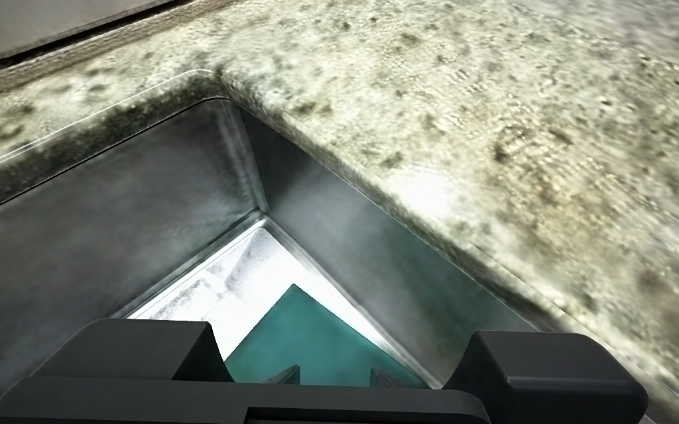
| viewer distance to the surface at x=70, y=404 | 3 cm. |
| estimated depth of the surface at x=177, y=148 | 19 cm. |
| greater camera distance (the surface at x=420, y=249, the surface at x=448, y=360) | The surface at x=448, y=360. |
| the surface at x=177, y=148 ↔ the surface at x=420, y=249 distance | 15 cm. |
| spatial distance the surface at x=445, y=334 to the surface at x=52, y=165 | 21 cm. |
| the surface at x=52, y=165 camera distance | 14 cm. |
